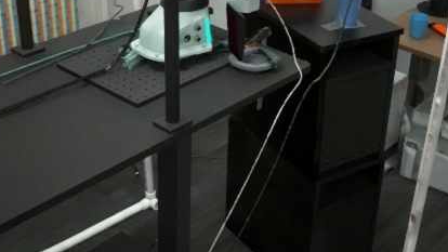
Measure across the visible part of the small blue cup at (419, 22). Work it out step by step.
True span ≈ 11.1 cm
Endpoints: (419, 12), (419, 40)
Apparent span = 40 − 12 = 28 px
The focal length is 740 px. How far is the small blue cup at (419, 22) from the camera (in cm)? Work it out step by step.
Depth = focal length × true span / apparent span = 740 × 11.1 / 28 = 293.4 cm
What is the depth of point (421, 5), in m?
3.191
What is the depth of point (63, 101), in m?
1.738
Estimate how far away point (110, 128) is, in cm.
164.5
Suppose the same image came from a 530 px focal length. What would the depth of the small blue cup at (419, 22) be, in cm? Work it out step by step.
Depth = focal length × true span / apparent span = 530 × 11.1 / 28 = 210.1 cm
